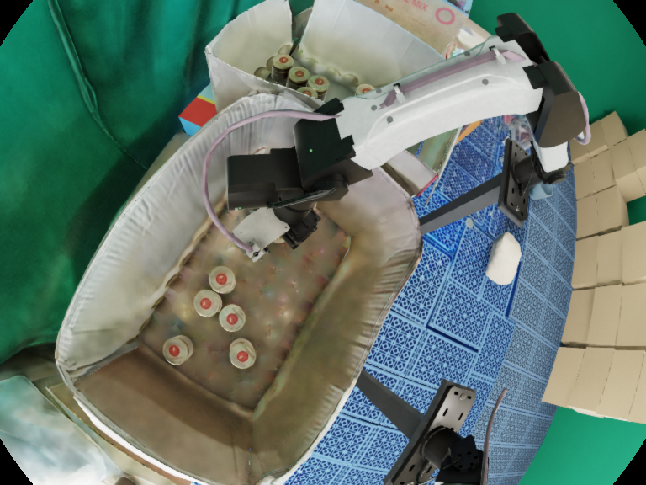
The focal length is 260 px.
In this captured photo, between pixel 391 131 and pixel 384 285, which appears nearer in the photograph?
pixel 391 131

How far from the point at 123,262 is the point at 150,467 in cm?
37.4

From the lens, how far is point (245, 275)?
51.2 cm

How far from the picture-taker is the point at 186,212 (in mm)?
380

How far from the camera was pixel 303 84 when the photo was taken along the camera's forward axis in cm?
51.3

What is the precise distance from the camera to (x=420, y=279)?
1384 mm

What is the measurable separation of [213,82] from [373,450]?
5.669 feet

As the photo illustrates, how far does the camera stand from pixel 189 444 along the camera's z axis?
0.760ft

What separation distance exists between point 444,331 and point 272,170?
145.8 centimetres

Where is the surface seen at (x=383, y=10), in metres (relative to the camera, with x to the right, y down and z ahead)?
(0.201, -0.776, 0.611)

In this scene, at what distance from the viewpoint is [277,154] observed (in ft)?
0.902

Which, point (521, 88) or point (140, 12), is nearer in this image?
point (521, 88)

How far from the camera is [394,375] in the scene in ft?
4.115

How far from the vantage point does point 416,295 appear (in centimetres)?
136.1

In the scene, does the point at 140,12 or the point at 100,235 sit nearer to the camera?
the point at 140,12

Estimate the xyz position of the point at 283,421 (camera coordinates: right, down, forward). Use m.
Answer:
(-0.061, 0.279, 0.337)

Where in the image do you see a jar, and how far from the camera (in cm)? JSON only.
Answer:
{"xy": [205, 304], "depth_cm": 41.8}

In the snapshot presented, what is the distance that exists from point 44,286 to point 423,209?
165.3 centimetres
